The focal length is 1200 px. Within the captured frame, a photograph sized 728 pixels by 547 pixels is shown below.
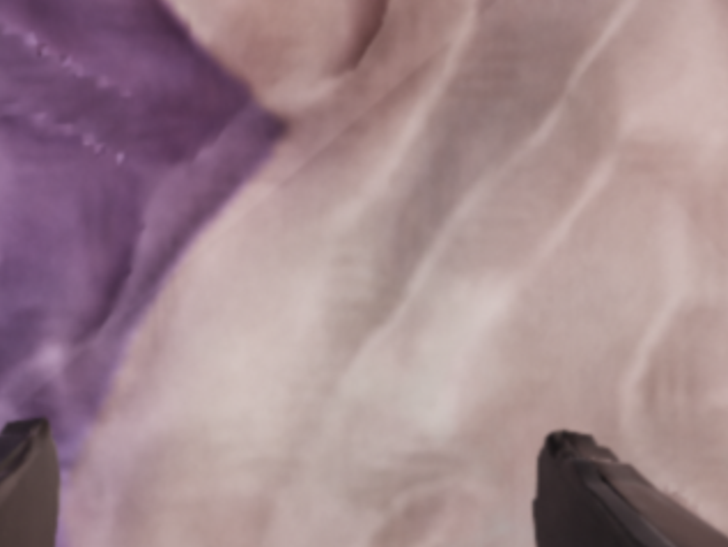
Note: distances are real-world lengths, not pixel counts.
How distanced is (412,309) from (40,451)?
0.069 m

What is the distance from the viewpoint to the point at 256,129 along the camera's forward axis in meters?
0.187

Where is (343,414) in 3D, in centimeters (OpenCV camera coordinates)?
(-0.3, 2.2, 18.5)

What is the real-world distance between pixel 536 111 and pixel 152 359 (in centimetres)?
7.2

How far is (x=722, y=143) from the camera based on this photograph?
0.632ft

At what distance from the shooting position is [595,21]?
7.61 inches

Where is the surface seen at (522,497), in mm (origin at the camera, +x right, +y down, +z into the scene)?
(25, 35, 187)

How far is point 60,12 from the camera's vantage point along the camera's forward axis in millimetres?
175

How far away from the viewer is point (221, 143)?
0.187 m

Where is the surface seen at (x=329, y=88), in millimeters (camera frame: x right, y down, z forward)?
(-5, -29, 189)

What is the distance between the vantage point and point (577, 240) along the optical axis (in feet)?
0.625

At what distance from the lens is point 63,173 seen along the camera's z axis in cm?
17.9

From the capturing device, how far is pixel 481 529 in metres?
0.185

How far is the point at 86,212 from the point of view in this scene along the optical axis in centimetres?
18.0
